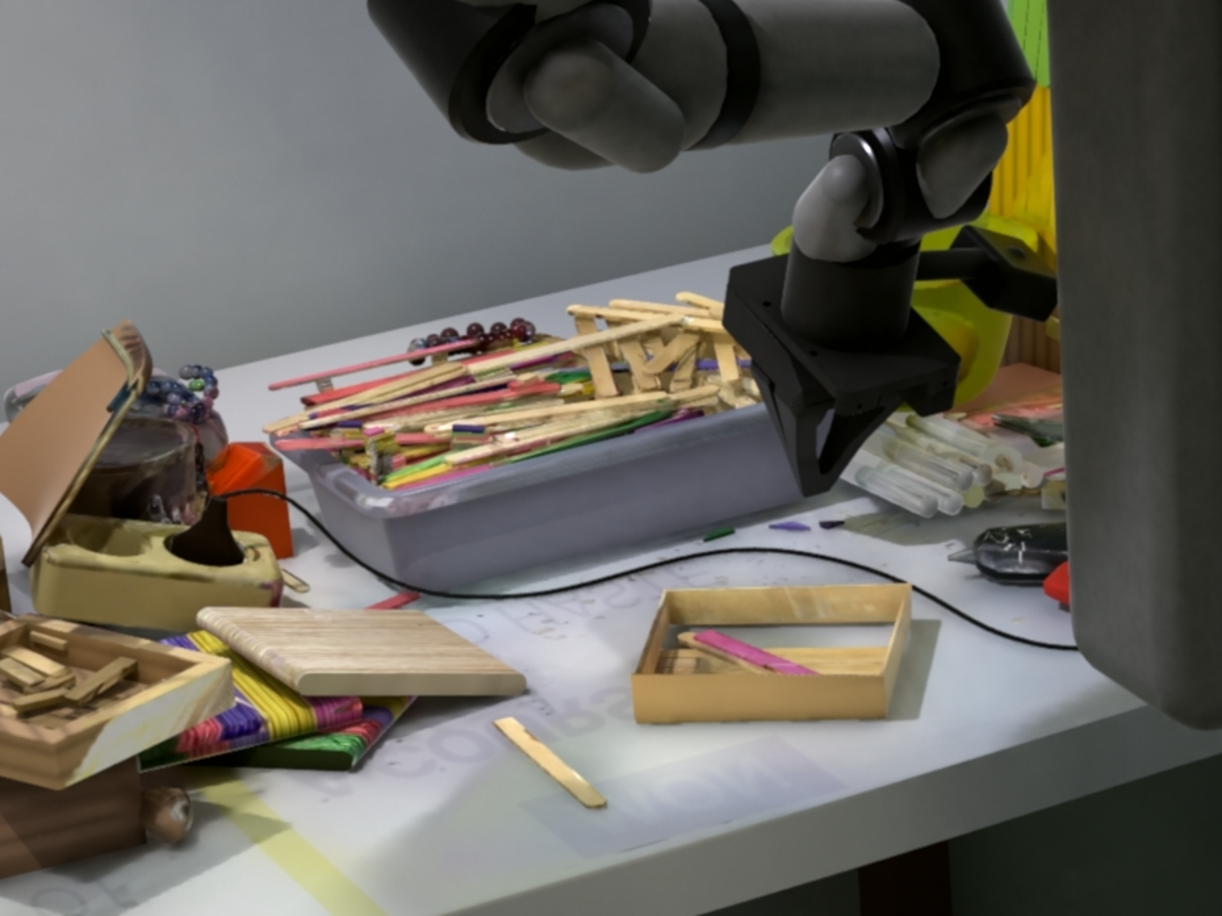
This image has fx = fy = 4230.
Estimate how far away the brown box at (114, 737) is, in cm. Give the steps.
Real size ~ 8.9 cm
Edge pixels: (114, 632), (114, 851)
Apparent size = 851 - 632 = 219 px
Depth = focal length * real size / apparent size = 4230 * 8.9 / 219 = 171.9 cm
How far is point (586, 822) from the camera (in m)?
1.67
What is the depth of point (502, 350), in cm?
200.9
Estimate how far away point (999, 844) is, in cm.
247.8
